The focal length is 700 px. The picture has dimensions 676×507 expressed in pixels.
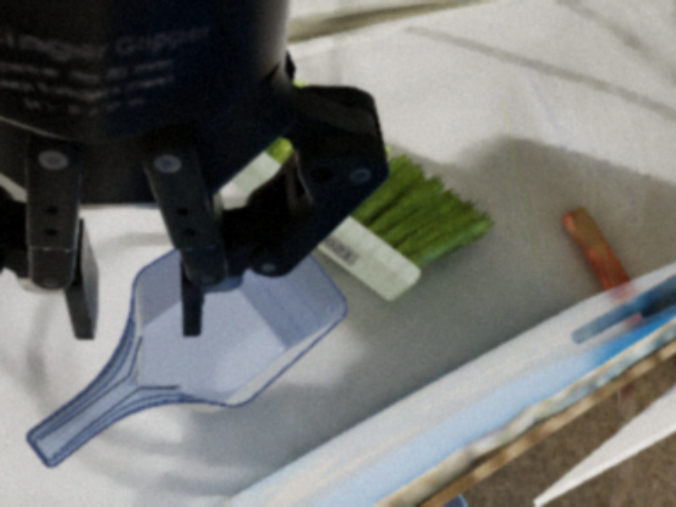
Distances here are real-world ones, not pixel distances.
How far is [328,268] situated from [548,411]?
26.3cm

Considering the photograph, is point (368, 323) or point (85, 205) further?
point (368, 323)

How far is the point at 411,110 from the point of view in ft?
1.374

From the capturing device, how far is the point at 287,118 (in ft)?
0.528

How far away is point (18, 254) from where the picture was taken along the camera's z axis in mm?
195

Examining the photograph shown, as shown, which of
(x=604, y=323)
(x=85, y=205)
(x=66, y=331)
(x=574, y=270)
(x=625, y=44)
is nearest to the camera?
(x=604, y=323)

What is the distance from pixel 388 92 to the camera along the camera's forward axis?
418 mm

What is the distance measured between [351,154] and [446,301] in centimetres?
22.3

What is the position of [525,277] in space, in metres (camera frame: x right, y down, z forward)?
(0.108, 0.014, 0.403)

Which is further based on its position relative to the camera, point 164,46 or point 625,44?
point 625,44

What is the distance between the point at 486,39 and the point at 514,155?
86mm

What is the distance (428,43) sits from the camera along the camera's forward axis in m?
0.444

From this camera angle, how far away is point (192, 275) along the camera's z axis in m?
0.206

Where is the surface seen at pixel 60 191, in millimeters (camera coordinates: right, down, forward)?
(-65, -15, 162)

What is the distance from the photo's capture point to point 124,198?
0.178 meters

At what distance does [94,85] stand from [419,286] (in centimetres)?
28.5

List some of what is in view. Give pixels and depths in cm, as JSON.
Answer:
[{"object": "green brush", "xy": [440, 226], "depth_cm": 35.7}, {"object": "orange stick", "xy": [587, 233], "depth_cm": 41.9}]

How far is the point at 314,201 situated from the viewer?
0.183 m
